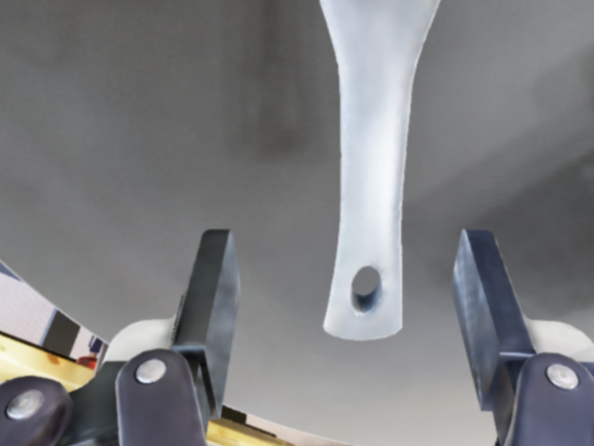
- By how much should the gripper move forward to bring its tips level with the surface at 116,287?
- That'd be 6.3 inches.
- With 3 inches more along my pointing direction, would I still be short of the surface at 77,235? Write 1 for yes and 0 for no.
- 1
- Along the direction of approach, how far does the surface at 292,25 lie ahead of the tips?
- 4.9 inches from the fingertips.
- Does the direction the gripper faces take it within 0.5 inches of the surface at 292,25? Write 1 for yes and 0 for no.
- 0
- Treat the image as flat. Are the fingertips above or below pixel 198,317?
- The fingertips appear above pixel 198,317 in the image.
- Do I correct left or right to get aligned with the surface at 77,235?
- Hmm, left.
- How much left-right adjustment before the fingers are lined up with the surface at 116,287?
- It's 6.1 inches to the left.
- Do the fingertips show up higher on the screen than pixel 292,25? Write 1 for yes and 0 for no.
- 0.
